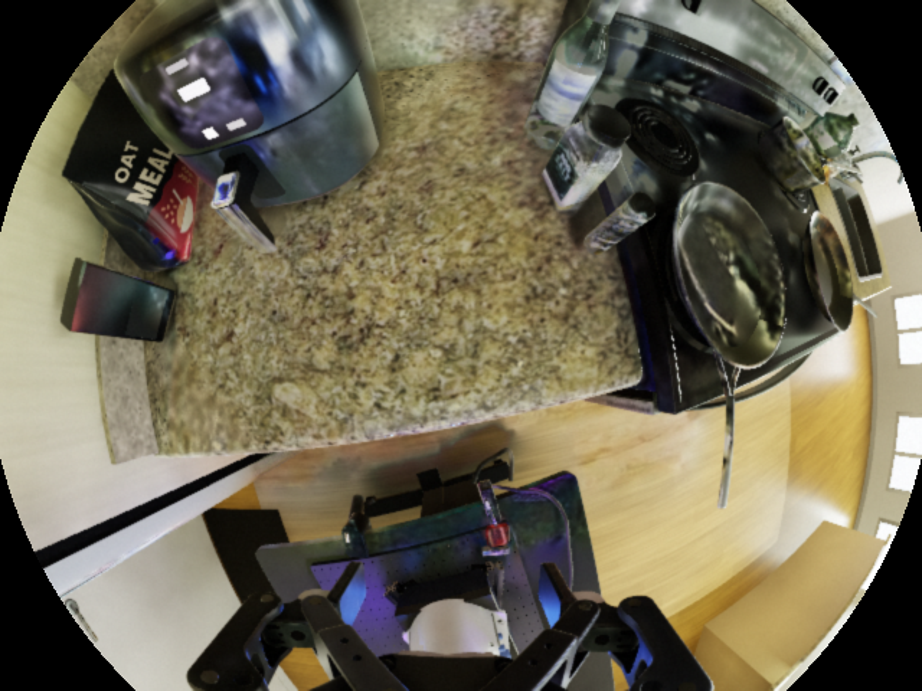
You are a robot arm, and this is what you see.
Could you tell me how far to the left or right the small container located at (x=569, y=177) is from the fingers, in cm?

Estimate: 14.4 cm right.

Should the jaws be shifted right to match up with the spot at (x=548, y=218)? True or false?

True.

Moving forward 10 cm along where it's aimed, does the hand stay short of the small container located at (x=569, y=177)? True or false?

True.

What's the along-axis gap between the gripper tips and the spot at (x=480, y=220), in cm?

23.5 cm forward.

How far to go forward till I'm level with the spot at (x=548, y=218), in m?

Roughly 0.240 m.

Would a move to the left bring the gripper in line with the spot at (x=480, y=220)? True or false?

False.

